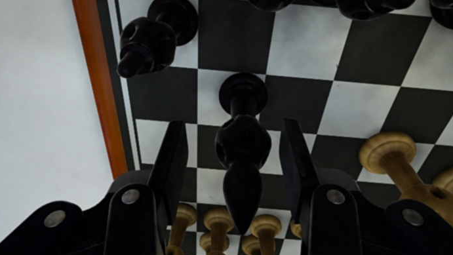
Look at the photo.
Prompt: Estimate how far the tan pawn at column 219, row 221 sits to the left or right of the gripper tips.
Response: 1.1 centimeters to the left

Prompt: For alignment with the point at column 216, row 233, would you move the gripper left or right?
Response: left

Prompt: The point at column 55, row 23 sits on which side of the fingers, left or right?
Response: left

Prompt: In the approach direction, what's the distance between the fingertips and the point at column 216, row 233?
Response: 2.3 centimeters

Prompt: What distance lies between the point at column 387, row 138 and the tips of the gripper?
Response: 10.7 centimeters

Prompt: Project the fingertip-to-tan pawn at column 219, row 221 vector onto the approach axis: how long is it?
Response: 3.2 centimeters

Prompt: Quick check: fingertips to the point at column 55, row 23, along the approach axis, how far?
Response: 6.1 centimeters

